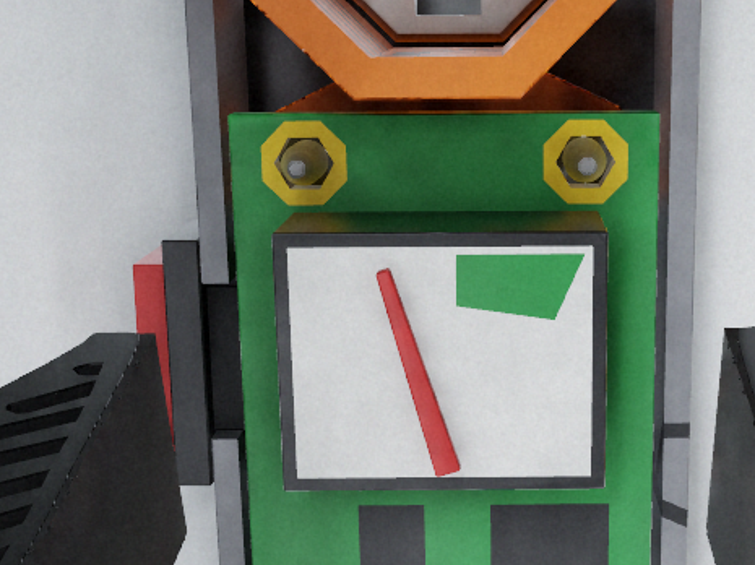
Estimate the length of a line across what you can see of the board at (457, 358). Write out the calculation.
Real size ≈ 6.1 cm
Edges: (242, 360), (654, 357)
Apparent size = √((654 − 242)² + (360 − 357)²) = 412 px
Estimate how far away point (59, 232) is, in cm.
19.8
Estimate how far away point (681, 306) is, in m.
0.177
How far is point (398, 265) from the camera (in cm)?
15.7
